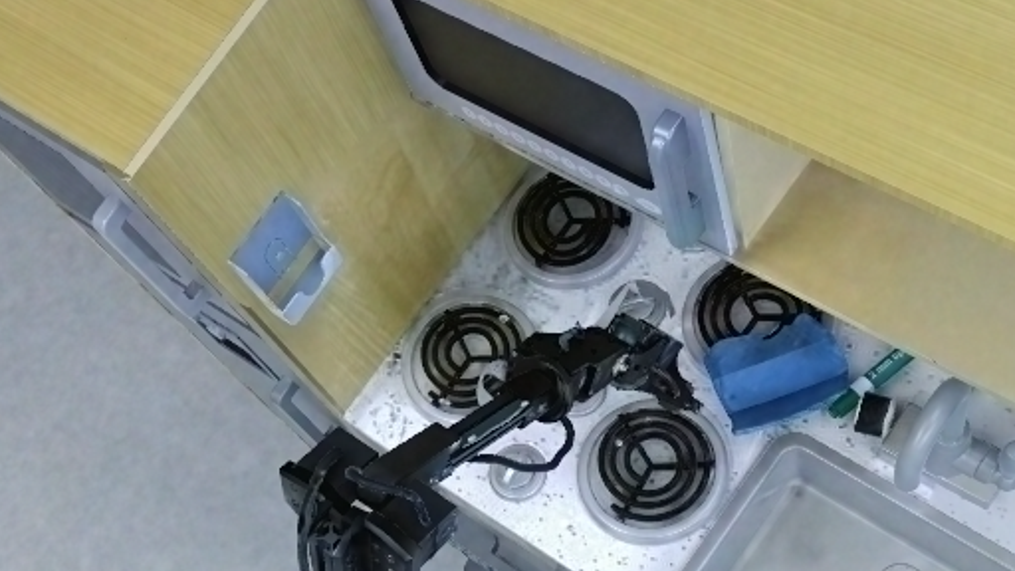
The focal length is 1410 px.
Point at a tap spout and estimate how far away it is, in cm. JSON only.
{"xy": [942, 421], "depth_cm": 100.0}
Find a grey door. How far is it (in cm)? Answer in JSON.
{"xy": [70, 189], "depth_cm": 116.8}
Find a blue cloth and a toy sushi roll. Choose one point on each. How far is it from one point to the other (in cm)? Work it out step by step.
Blue cloth: at (750, 375), depth: about 122.9 cm
Toy sushi roll: at (879, 421), depth: about 117.2 cm
Offset across the image: about 10.1 cm
Depth offset = 122.9 - 117.2 = 5.7 cm
Distance = sqrt(offset across the image^2 + depth offset^2) = sqrt(10.1^2 + 5.7^2) = 11.6 cm
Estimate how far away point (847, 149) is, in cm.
80.7
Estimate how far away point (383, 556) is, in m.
0.85
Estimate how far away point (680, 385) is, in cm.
113.1
